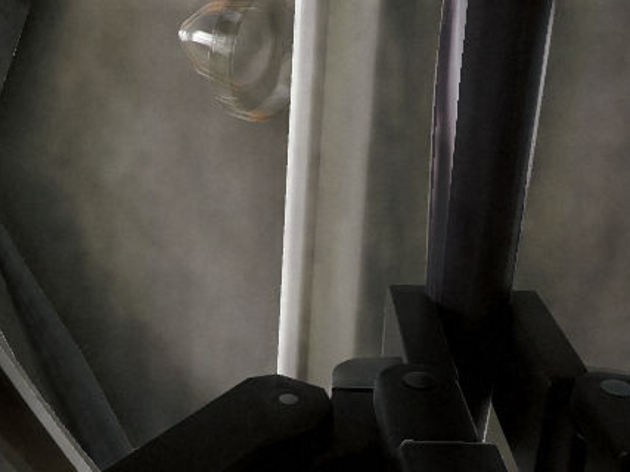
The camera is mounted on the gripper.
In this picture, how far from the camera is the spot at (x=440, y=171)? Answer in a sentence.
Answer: I'd say 0.150 m.
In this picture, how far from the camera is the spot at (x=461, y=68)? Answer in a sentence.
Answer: I'd say 0.142 m.
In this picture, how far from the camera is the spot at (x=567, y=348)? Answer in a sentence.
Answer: I'd say 0.144 m.
